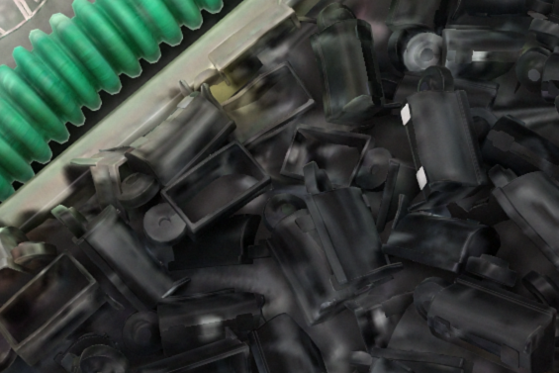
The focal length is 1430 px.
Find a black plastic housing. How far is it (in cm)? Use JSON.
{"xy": [522, 326], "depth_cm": 31.8}
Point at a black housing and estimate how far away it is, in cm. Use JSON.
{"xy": [443, 151], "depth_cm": 35.1}
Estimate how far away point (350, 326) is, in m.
0.355
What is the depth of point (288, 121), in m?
0.392
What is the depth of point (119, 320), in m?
0.375
